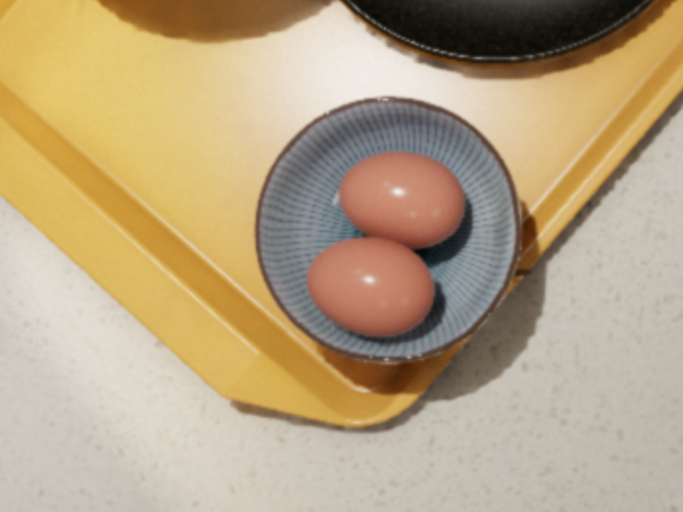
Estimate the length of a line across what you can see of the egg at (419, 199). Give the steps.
True size ≈ 5.6 cm
Edges: (339, 199), (464, 199)
Size in pixels = 464 − 339 = 125 px
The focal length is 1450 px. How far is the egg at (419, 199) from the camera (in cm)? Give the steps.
Depth = focal length × true size ÷ size in pixels = 1450 × 5.6 ÷ 125 = 65.0 cm
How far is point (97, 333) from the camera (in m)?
0.72
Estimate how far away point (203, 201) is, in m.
0.71
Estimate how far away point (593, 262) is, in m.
0.68
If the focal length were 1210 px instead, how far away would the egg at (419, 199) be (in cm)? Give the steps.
Depth = focal length × true size ÷ size in pixels = 1210 × 5.6 ÷ 125 = 54.2 cm
